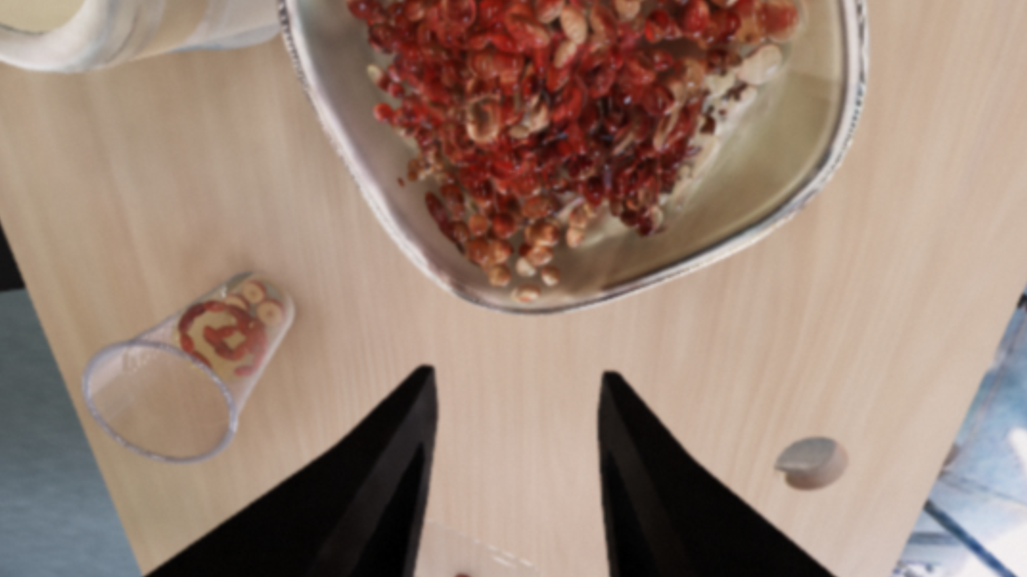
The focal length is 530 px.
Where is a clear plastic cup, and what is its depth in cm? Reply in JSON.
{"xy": [182, 370], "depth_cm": 29.2}
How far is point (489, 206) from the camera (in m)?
0.184
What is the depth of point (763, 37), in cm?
16.1
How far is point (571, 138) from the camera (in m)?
0.145
